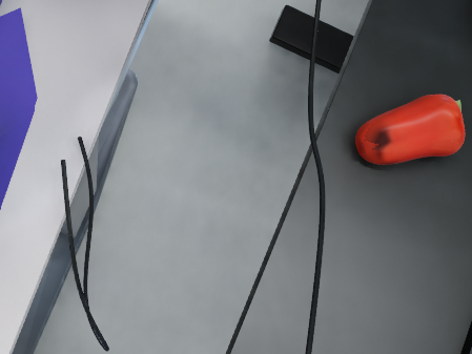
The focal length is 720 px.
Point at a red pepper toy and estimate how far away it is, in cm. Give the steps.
Position in the image: (443, 128)
Endpoints: (355, 137), (463, 121)
Size in the image = √((463 − 355)² + (137 − 121)²) = 109 px
Physical size ≈ 7.5 cm
Distance = focal length × physical size / size in the image = 720 × 7.5 / 109 = 49.5 cm
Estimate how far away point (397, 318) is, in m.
0.541
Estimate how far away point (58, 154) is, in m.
0.412
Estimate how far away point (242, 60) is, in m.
1.297
